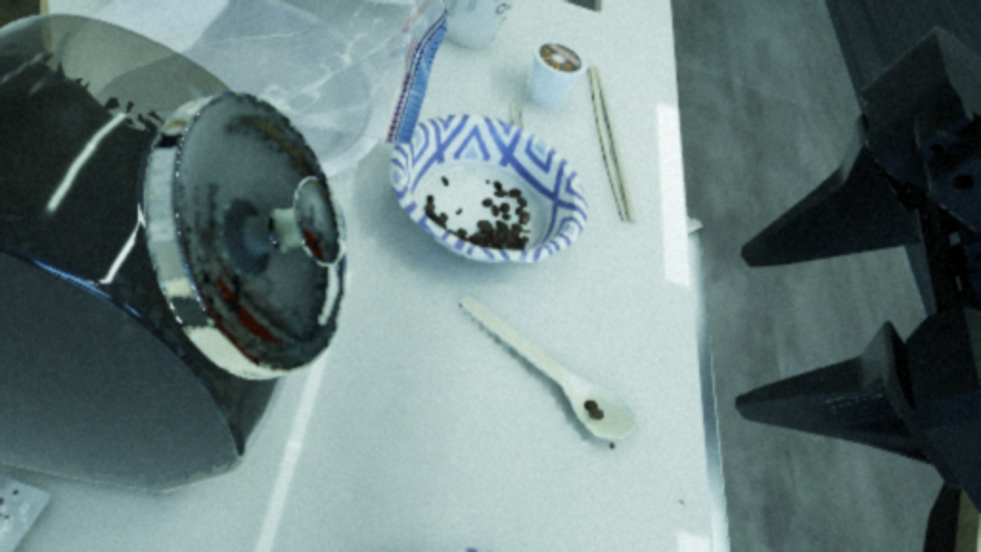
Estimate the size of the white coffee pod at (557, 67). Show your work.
Physical span ≈ 6.1 cm
Edges: (550, 109), (562, 42)
Span in the image = √((562 − 550)² + (109 − 42)²) = 68 px
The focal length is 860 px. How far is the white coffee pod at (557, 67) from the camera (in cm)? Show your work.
Depth = focal length × physical span / span in the image = 860 × 6.1 / 68 = 77.1 cm
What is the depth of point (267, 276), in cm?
37.3
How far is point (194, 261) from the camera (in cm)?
33.4
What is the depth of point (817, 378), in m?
0.31
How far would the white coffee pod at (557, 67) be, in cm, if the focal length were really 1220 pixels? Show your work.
Depth = focal length × physical span / span in the image = 1220 × 6.1 / 68 = 109.4 cm
